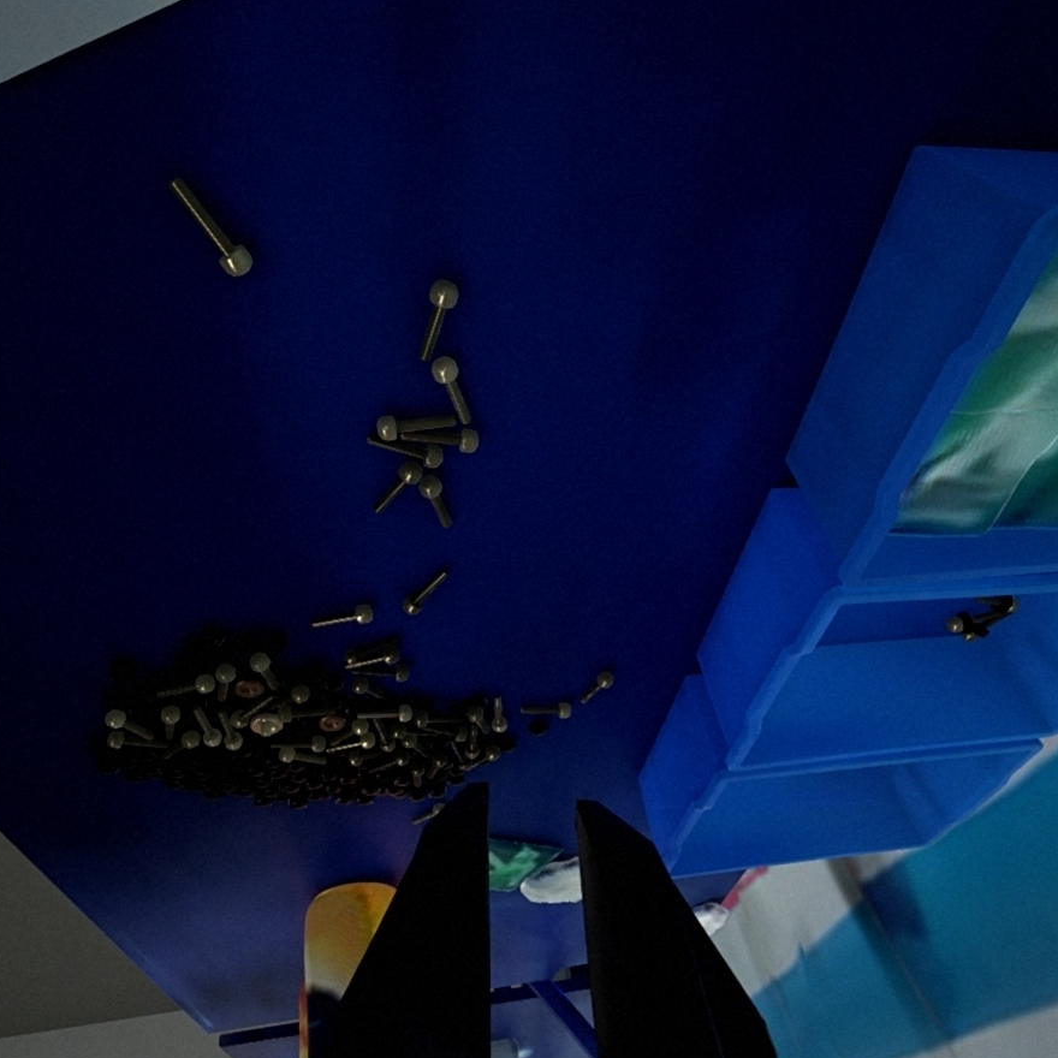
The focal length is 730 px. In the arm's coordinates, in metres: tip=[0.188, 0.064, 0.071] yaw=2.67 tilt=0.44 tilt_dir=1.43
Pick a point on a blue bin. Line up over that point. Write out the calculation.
Blue bin: pixel (986, 202)
Spot straight below the gripper: (464, 422)
Offset right in the picture ≈ 0.101 m
Offset up in the picture ≈ 0.058 m
Picture right, in the arm's axes = (cos(yaw), sin(yaw)) = (cos(2.67), sin(2.67)) = (-0.891, 0.454)
Picture up, in the arm's axes = (-sin(yaw), cos(yaw)) = (-0.454, -0.891)
Move = offset right × picture right + offset up × picture up = 0.101 × (-0.891, 0.454) + 0.058 × (-0.454, -0.891) = (-0.116, -0.006) m
Goal = tip + move = (0.188, 0.064) + (-0.116, -0.006) = (0.072, 0.058) m
Distance to move = √((-0.116)² + (-0.006)²) = 0.116 m
Already lined up (within 0.02 m)? 0.116 ≥ 0.02, so no
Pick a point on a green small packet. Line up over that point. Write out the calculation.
Green small packet: pixel (505, 873)
Spot straight below the gripper: (464, 422)
Offset right in the picture ≈ 0.010 m
Offset up in the picture ≈ -0.302 m
Picture right, in the arm's axes = (cos(yaw), sin(yaw)) = (cos(2.67), sin(2.67)) = (-0.891, 0.454)
Picture up, in the arm's axes = (-sin(yaw), cos(yaw)) = (-0.454, -0.891)
Move = offset right × picture right + offset up × picture up = 0.010 × (-0.891, 0.454) + (-0.302) × (-0.454, -0.891) = (0.128, 0.274) m
Goal = tip + move = (0.188, 0.064) + (0.128, 0.274) = (0.316, 0.338) m
Distance to move = √(0.128² + 0.274²) = 0.302 m
Already lined up (within 0.02 m)? 0.302 ≥ 0.02, so no
